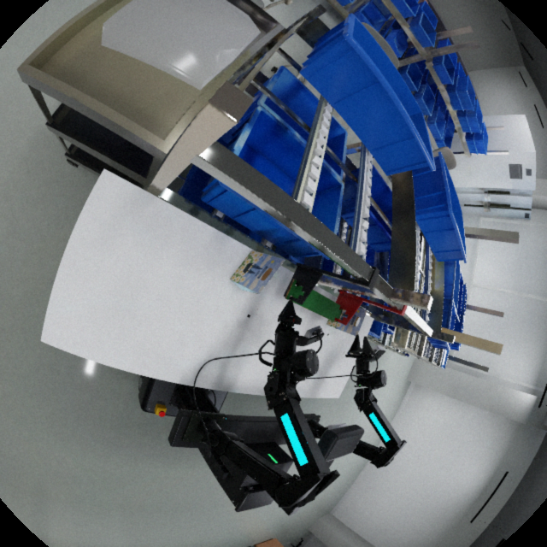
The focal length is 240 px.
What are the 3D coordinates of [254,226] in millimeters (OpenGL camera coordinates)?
(-64, 155, -800)

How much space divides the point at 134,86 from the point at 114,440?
2000 mm

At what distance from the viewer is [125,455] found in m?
1.239

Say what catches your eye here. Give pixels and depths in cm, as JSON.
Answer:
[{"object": "flower gift bag", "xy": [255, 280], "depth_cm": 67.4}, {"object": "red flat bracket", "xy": [354, 302], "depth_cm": 91.1}, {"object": "white flat sheet", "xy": [178, 41], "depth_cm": 38.2}]

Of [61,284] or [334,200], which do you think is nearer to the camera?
[61,284]

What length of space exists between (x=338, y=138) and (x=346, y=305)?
80.5 cm

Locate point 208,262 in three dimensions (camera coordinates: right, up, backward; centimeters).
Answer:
(-19.0, 3.2, -70.2)

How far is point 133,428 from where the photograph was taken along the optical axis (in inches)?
50.54

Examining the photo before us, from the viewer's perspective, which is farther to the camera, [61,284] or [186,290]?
[186,290]

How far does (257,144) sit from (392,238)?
1.958ft

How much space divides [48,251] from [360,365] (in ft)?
5.267

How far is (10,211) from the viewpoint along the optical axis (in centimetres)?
72.6

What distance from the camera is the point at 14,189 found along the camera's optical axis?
0.719m

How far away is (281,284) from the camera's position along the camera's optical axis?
0.870 m

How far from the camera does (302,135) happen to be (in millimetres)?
1067

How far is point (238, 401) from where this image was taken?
5.826ft

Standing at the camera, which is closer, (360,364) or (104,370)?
(360,364)

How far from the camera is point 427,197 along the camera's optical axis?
32.79 inches
